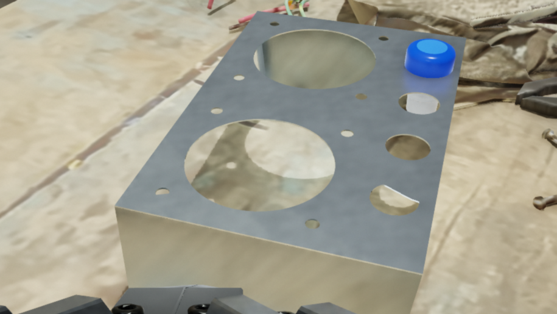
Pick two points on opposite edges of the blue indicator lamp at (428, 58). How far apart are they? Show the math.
True size ~ 2.7 cm
Endpoints: (405, 58), (455, 58)
Size in pixels = 455 - 405 = 50 px
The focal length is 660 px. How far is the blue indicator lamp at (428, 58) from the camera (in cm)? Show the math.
Depth = focal length * true size / size in pixels = 660 * 2.7 / 50 = 35.6 cm
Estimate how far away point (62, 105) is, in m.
0.47
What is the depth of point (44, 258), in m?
0.36
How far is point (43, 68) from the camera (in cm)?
51.3
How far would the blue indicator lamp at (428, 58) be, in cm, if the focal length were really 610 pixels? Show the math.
Depth = focal length * true size / size in pixels = 610 * 2.7 / 50 = 32.9 cm
